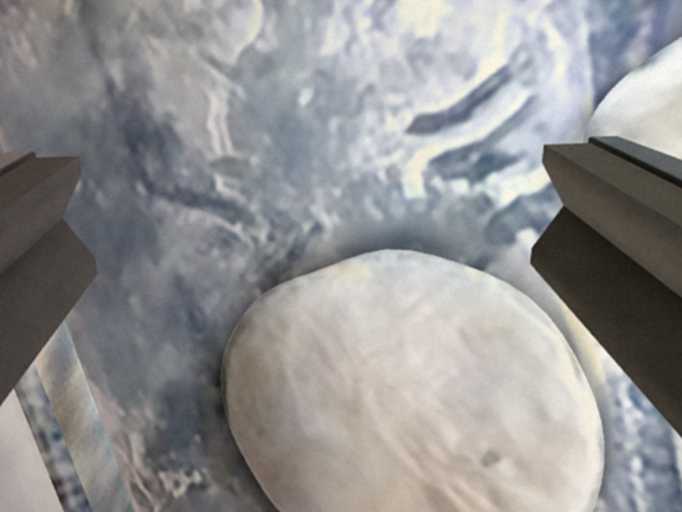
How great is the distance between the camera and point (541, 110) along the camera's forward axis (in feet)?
0.707

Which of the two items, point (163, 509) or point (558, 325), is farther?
point (163, 509)

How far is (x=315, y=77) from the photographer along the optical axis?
22.9 centimetres

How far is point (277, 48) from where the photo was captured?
0.230m

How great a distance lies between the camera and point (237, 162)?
0.244 meters

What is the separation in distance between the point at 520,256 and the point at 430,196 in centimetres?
4.0

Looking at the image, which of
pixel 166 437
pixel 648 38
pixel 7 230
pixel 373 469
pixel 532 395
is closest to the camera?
pixel 7 230

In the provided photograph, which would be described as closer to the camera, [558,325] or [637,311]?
[637,311]

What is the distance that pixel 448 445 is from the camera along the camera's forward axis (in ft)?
0.774

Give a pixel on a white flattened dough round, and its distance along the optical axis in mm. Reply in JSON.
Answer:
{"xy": [499, 461], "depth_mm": 233}

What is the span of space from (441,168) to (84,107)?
0.157 m

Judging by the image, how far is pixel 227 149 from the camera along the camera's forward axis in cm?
24.4

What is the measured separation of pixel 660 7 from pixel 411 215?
10.7 cm

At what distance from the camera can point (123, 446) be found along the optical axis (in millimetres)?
288

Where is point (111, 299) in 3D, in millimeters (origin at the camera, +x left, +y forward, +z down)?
(107, 272, 20)

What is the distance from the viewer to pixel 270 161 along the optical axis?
9.48 inches

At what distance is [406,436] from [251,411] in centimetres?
6.5

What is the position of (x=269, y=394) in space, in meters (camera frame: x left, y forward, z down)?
(0.030, 0.250, 0.057)
